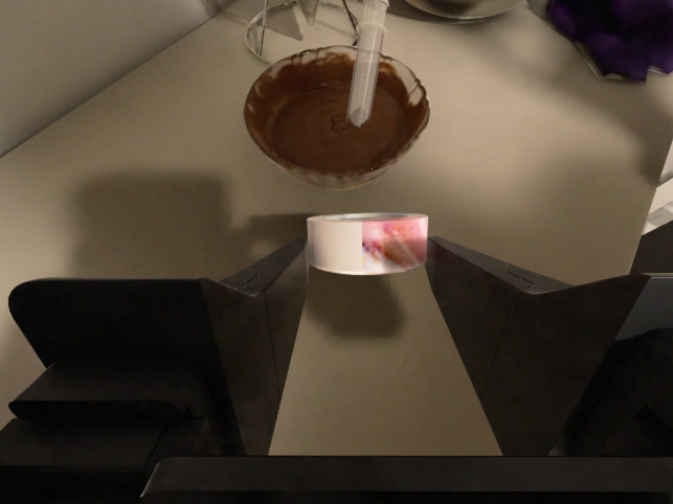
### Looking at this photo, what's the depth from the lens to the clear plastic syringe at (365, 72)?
About 194 millimeters

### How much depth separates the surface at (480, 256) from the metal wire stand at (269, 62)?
About 197 millimeters

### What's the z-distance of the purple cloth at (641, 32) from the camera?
About 256 millimeters

